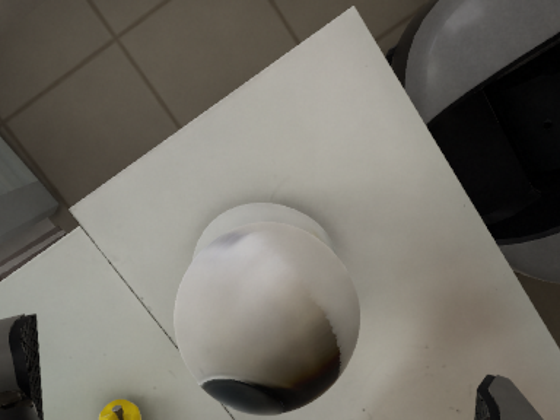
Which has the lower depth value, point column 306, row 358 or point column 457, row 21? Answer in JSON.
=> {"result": "point column 306, row 358"}
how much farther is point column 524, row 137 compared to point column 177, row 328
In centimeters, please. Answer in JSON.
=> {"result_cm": 80.2}
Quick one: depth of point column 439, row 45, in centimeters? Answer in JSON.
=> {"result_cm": 86.5}
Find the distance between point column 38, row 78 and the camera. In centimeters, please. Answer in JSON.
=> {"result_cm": 118.2}
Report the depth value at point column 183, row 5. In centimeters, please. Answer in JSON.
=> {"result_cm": 115.8}
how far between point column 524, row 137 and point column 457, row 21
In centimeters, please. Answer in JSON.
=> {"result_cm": 29.2}
